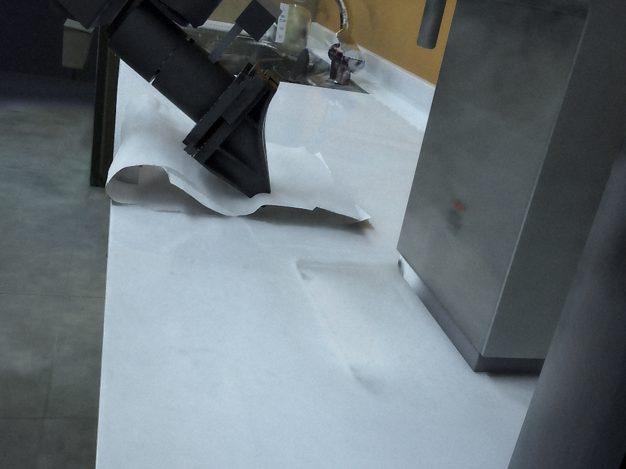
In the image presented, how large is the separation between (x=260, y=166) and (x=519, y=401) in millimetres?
330

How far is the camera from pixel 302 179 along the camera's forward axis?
0.773 metres

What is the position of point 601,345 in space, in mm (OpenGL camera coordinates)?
(97, -38, -234)

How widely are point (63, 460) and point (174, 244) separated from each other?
1130mm

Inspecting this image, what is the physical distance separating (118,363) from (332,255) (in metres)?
0.255

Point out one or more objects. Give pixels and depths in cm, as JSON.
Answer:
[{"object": "soap bottle", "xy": [293, 15], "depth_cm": 193.4}, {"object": "faucet", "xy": [348, 54], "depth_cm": 151.1}]

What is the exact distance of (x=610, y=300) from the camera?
23.3 centimetres

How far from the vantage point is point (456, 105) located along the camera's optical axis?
20.70 inches

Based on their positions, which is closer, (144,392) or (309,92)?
(144,392)

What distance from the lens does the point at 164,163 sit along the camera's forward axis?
0.635 metres

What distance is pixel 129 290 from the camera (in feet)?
1.627

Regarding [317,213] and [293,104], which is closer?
[317,213]

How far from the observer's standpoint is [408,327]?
52.1 cm

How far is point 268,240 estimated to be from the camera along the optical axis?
628 millimetres

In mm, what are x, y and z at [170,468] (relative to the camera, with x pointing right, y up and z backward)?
(-70, -114, -339)

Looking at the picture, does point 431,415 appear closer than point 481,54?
Yes

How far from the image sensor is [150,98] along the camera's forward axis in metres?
0.801

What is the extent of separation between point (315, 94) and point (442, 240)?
0.862 m
